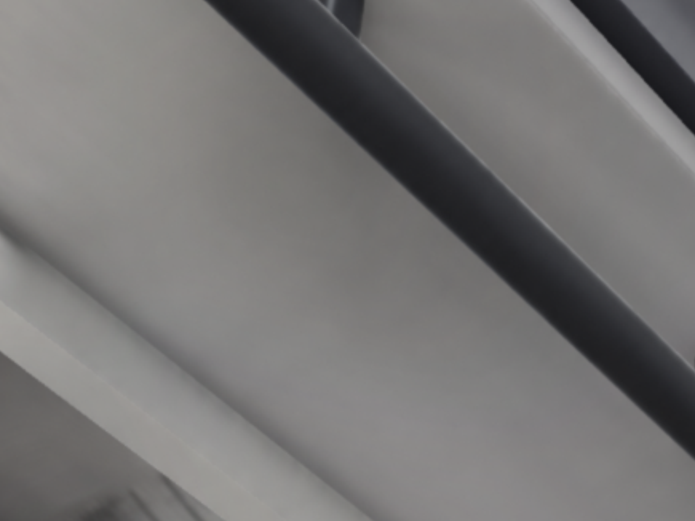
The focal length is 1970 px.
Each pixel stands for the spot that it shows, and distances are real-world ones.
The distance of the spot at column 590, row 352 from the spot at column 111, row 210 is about 91 millimeters.
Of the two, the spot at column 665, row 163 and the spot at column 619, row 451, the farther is the spot at column 619, row 451.
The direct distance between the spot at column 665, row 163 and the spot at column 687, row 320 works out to 40 millimeters.
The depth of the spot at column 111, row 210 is 358 millimeters.
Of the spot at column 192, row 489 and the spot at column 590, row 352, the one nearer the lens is the spot at column 590, row 352.
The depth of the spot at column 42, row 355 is 371 millimeters.
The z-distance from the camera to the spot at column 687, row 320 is 367 millimeters.
